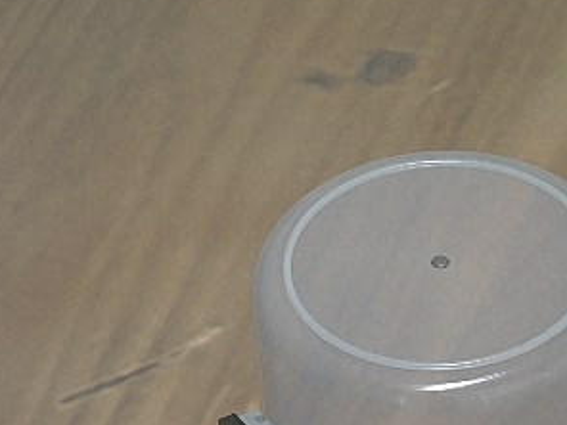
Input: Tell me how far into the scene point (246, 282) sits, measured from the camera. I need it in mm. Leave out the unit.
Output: 948
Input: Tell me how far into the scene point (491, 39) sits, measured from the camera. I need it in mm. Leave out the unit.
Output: 1004
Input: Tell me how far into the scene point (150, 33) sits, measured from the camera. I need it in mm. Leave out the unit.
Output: 1013
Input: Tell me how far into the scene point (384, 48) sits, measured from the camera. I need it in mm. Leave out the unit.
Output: 1004
